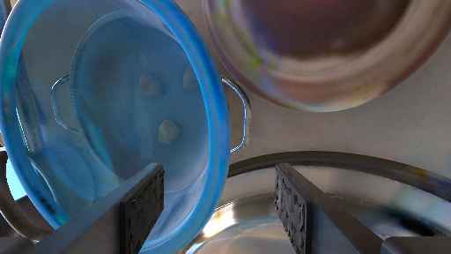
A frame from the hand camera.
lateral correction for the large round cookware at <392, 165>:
right
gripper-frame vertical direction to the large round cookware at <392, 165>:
down
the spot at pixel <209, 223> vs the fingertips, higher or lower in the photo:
lower
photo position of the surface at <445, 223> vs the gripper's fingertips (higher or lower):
lower
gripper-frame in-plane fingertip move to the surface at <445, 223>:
239 millimeters to the right, then 88 millimeters down
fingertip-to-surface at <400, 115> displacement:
181 millimeters to the right, then 28 millimeters up, then 148 millimeters forward
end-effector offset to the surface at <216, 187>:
4 millimeters to the left, then 25 millimeters down, then 77 millimeters forward
